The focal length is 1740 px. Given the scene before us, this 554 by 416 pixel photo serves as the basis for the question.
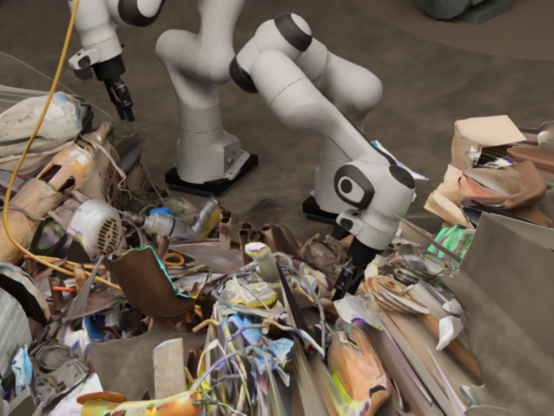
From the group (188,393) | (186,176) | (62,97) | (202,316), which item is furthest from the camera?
(186,176)

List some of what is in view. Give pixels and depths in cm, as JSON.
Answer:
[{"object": "silver electric motor", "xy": [86, 214], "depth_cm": 403.2}, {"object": "wooden board", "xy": [167, 385], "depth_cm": 361.5}, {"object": "curved brown sheet", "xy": [169, 300], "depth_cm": 376.8}, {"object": "yellow-orange cable", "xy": [47, 261], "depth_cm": 391.5}]

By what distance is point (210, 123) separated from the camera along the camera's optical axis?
179.00 inches

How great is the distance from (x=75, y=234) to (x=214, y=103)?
2.239 ft

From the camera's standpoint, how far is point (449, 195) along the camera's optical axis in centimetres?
401.5

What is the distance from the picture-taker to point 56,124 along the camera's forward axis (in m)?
4.092

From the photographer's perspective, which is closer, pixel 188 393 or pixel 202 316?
pixel 188 393

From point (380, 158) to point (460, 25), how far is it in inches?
74.82

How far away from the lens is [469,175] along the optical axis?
397.6 centimetres

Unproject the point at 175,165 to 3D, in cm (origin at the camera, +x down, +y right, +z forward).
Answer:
(-11.5, -27.5, 468.5)

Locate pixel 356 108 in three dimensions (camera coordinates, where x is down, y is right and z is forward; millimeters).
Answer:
(-241, 195, 4236)

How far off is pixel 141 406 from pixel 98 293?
0.522 meters

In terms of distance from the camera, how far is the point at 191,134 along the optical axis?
14.950 ft

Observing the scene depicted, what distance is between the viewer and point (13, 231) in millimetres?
4042

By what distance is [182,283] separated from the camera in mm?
3959

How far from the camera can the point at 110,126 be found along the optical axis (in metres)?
4.272

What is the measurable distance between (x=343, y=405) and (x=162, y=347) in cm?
41.6

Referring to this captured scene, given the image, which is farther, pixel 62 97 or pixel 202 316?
pixel 62 97
